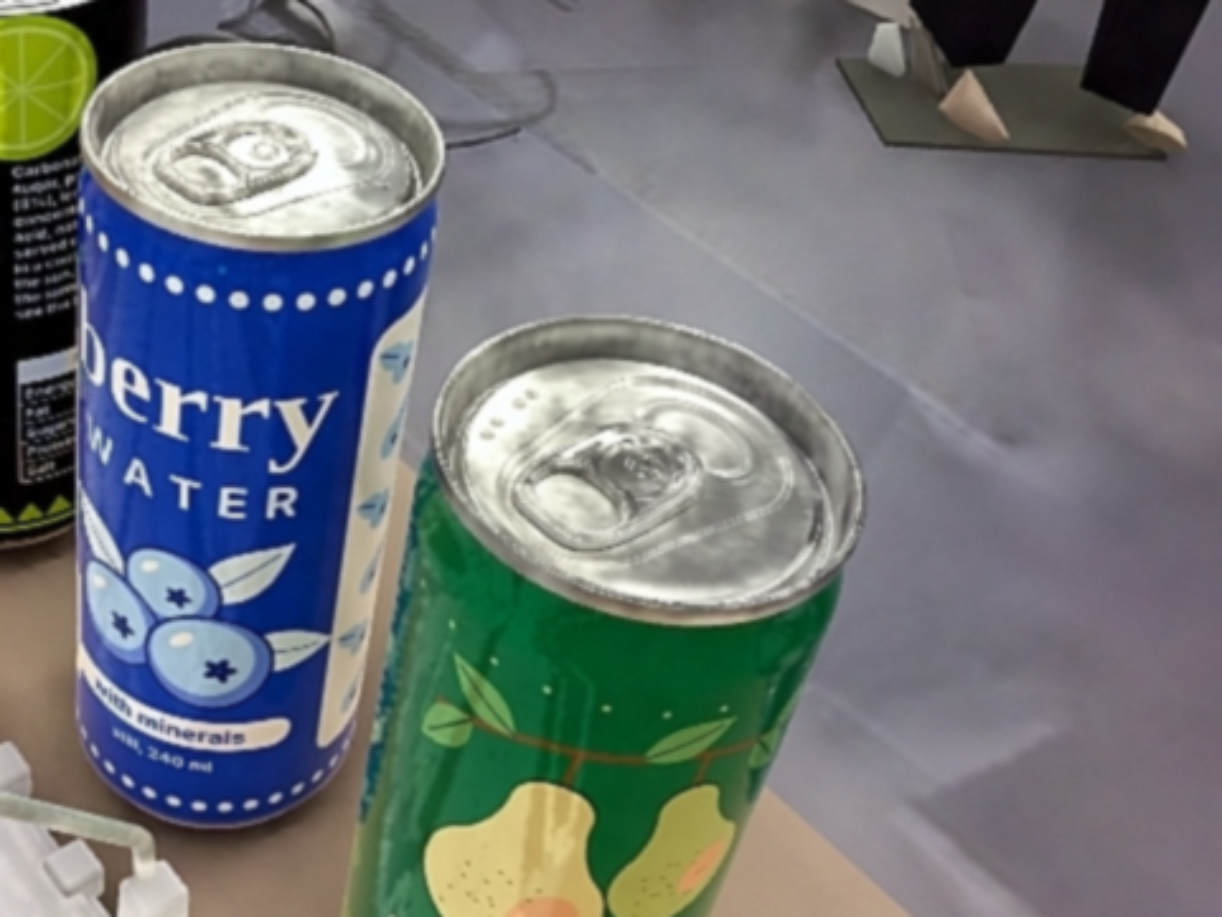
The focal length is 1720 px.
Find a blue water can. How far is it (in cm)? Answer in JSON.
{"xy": [247, 501], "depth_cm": 25.3}
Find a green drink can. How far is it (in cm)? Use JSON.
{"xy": [671, 669], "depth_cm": 18.6}
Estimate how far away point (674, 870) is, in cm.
21.2
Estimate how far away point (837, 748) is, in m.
1.520
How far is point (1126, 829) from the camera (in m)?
1.491
